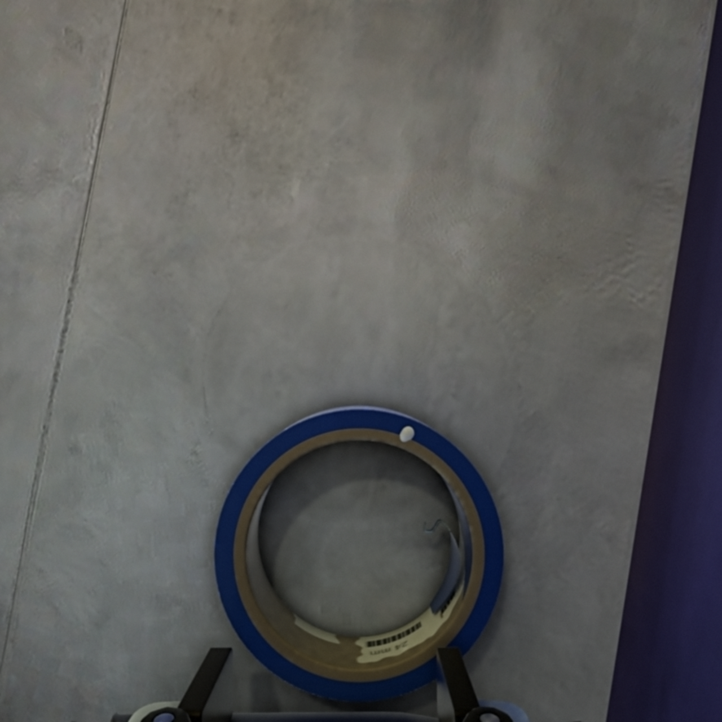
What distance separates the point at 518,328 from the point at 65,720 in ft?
0.72

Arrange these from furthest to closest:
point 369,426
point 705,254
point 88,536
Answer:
point 705,254, point 88,536, point 369,426

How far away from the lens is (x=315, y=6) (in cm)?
22.2

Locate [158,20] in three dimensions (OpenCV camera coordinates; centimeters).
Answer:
(-7.7, -13.0, 22.1)

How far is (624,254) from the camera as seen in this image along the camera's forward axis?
0.22 meters

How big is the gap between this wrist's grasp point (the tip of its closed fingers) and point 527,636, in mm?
74

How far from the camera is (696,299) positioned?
25.2cm

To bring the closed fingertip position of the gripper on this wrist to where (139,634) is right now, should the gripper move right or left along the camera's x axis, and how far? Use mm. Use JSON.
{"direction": "left", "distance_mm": 73}

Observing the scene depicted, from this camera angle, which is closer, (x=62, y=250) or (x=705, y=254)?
(x=62, y=250)

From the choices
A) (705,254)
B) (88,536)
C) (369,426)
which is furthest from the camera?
(705,254)

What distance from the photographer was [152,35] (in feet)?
0.72

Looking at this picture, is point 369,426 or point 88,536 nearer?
point 369,426

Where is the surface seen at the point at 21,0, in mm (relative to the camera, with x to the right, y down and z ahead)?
(-129, -137, 221)

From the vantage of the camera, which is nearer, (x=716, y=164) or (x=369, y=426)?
(x=369, y=426)

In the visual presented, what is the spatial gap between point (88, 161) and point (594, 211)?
19.2cm

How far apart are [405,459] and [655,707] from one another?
15.1 centimetres

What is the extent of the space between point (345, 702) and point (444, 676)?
0.217 feet

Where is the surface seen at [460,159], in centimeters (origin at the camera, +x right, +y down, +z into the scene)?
(3.8, -7.6, 22.0)

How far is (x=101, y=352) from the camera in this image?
0.22 m

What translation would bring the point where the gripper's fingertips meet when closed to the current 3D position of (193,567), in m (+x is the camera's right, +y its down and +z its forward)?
(-0.054, -0.025, 0.025)

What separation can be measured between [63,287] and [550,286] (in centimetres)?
18.3

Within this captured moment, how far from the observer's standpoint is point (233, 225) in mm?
219

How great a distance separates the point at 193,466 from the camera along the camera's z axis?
21.6 cm

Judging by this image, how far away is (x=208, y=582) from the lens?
0.705 ft

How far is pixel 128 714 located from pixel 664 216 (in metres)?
0.26

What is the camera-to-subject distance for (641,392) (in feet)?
0.72

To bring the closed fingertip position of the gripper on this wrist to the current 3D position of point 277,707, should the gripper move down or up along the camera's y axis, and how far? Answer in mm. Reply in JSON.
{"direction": "down", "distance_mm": 26}
